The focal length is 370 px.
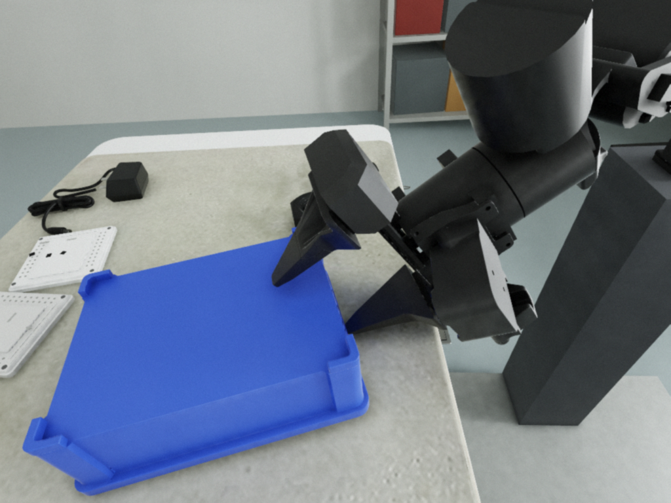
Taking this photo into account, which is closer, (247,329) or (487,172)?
(487,172)

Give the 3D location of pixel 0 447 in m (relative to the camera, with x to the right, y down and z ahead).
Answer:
(-0.237, 0.138, 0.262)

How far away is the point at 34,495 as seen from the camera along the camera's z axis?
23.9 centimetres

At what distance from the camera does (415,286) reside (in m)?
0.301

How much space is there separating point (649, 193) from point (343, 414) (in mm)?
511

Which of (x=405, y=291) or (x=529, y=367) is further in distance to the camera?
(x=529, y=367)

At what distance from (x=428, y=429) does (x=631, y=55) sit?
24.6 cm

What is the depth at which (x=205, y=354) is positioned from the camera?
0.774ft

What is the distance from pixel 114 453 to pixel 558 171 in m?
0.308

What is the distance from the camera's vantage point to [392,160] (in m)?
0.533

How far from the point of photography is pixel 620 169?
54.6cm

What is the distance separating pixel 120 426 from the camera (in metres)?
0.206

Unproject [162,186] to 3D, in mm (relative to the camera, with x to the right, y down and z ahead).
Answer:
(-239, -89, 513)

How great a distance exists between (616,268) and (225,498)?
0.603 meters

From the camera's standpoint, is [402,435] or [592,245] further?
[592,245]

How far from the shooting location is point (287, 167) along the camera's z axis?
0.534 metres

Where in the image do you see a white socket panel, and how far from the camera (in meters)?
(67,250), 0.407 meters

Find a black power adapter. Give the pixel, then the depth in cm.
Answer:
(123, 185), 47.4 cm

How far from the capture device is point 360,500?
0.227 m

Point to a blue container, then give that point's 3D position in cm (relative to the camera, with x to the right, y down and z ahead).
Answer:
[211,330], at (-8.4, 5.3, 25.0)
